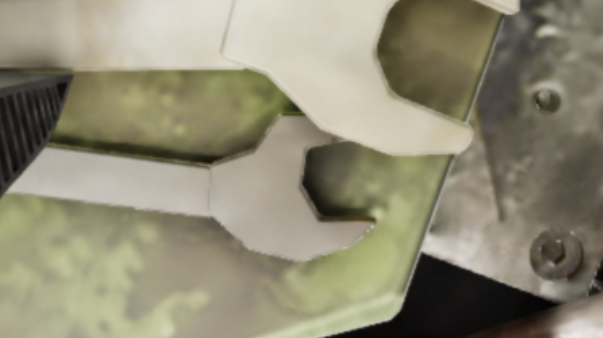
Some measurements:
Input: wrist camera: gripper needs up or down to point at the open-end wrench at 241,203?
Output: Down.
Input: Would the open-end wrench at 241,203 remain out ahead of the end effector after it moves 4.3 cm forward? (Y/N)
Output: N.
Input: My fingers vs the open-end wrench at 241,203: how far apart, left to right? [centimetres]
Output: 4.6 cm right.
